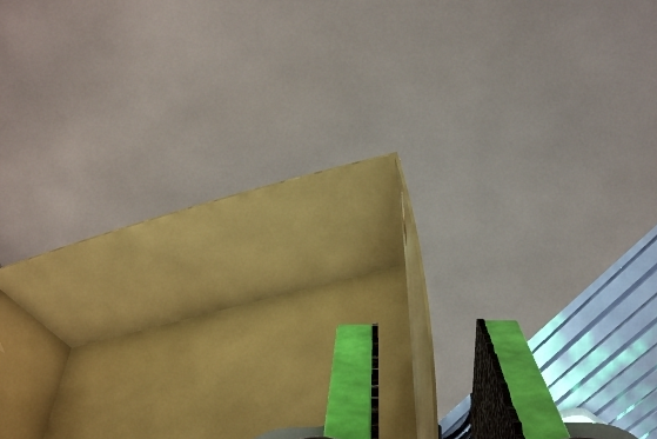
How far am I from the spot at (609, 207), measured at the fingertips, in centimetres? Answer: 23.0
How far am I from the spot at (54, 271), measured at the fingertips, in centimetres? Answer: 14.2
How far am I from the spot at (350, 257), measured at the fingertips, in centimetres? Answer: 8.1
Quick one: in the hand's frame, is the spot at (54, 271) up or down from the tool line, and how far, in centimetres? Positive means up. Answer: -1.2
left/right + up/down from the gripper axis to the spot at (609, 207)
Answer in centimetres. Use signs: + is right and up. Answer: [10.3, -2.4]
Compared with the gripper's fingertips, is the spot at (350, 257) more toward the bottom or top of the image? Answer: top
